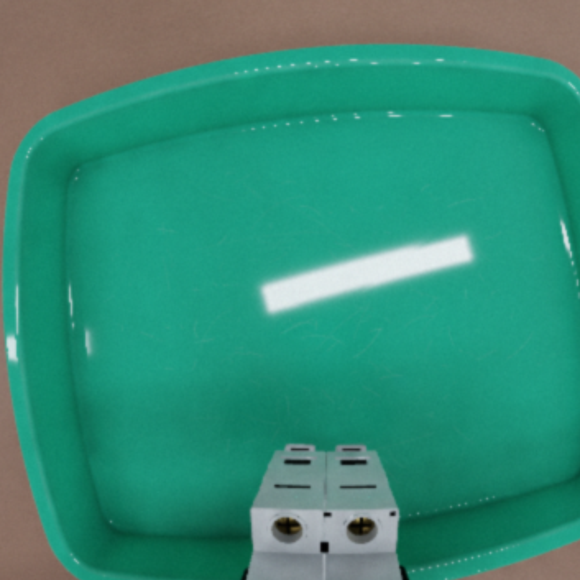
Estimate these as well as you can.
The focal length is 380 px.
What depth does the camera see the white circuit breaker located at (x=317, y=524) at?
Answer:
77 mm
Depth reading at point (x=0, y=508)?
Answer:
190 mm
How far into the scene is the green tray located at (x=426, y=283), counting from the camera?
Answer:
178 mm
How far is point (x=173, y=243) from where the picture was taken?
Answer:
192 mm
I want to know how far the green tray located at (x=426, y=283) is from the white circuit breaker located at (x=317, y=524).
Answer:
132 mm
